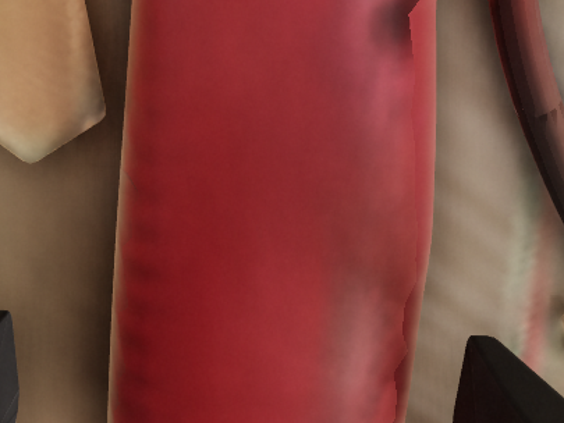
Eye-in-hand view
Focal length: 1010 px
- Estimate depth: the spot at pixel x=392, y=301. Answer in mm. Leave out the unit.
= 104
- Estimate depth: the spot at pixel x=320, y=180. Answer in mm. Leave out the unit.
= 96
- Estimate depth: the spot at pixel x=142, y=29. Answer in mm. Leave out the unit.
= 96
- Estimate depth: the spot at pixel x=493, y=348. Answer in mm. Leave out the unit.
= 109
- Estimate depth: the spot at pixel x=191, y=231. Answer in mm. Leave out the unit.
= 100
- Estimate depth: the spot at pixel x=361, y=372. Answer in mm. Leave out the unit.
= 106
